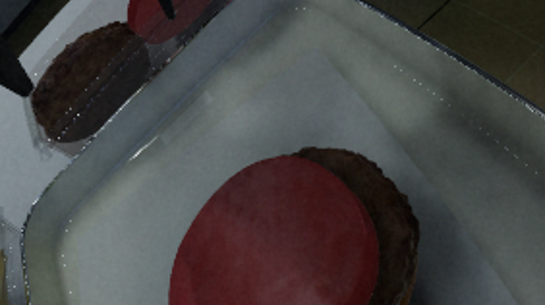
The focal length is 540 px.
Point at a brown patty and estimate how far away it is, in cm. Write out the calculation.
Position in the image: (64, 82)
Opposite edges: (34, 115), (110, 29)
Size in the image = sqrt((110 - 34)^2 + (115 - 29)^2) = 115 px
True size ≈ 7.4 cm
Depth = focal length * true size / size in the image = 540 * 7.4 / 115 = 34.7 cm
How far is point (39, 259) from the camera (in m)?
0.345
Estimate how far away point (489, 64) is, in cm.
119.1
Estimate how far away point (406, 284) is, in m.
0.165
